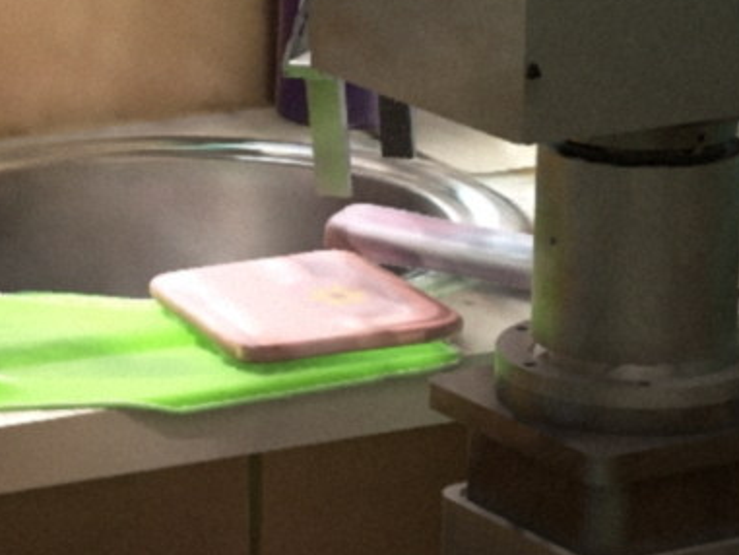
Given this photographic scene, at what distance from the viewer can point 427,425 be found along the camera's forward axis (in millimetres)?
2464

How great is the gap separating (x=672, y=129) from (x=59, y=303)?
58.9cm

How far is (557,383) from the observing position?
79.03 inches

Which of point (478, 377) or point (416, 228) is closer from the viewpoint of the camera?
point (478, 377)

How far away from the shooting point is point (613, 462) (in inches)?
77.68

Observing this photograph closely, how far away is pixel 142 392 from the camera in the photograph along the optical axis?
2321 mm

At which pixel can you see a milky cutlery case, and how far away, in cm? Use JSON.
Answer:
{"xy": [474, 245], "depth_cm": 253.9}

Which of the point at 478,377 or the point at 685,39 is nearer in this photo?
the point at 685,39

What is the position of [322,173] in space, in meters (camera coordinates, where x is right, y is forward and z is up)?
(-0.028, 2.529, 0.062)

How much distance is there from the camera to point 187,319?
2.419 meters

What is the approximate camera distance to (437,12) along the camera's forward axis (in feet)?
6.302

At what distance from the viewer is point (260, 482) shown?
241.8cm

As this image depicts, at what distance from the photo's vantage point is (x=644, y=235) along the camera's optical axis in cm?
199.2

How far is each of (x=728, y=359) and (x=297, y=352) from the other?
0.399 m

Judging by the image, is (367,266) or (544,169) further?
(367,266)

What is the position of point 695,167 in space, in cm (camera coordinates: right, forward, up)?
(15.4, 198.9, 5.2)

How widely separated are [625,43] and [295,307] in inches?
22.32

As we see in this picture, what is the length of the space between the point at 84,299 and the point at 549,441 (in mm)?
559
